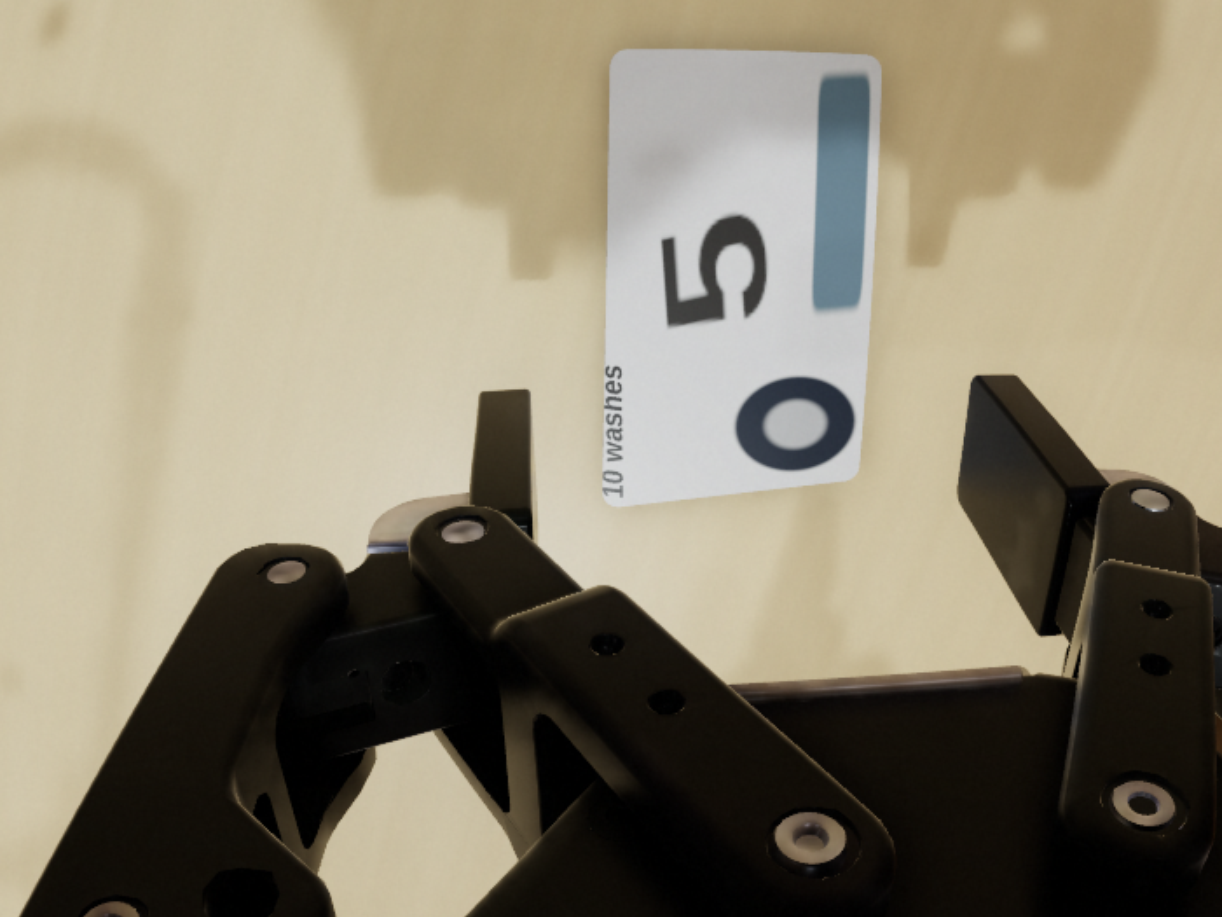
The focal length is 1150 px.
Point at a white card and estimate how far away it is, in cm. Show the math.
Position in the image: (741, 301)
Opposite edges: (738, 492), (745, 50)
Size in the image = √((745 − 738)² + (492 − 50)²) = 442 px
Physical size ≈ 8.3 cm
Depth = focal length × physical size ÷ size in the image = 1150 × 8.3 ÷ 442 = 21.6 cm
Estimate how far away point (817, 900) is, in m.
0.071
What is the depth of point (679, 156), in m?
0.194
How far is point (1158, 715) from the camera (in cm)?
8.3
